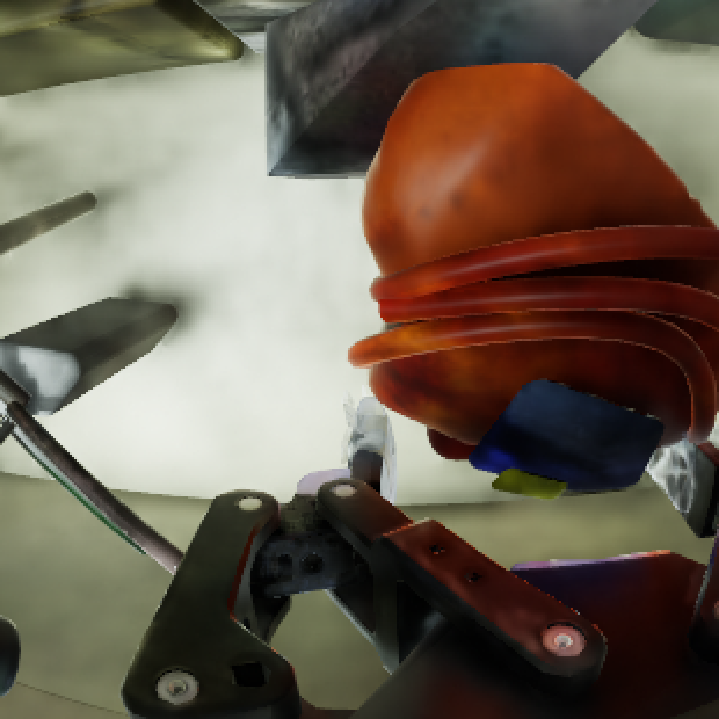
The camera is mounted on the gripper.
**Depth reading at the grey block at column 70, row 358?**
Looks like 6.3 inches.

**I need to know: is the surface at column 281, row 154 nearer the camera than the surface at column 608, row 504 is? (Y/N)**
Y

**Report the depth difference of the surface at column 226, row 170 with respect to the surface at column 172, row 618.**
It's 5.5 inches deeper.

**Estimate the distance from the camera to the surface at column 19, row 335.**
It's roughly 6.7 inches from the lens.

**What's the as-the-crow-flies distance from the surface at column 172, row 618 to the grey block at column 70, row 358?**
It's about 4.2 inches.

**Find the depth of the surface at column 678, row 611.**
Its depth is about 3.0 inches.

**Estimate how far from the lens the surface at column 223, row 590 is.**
3.4 inches, roughly.

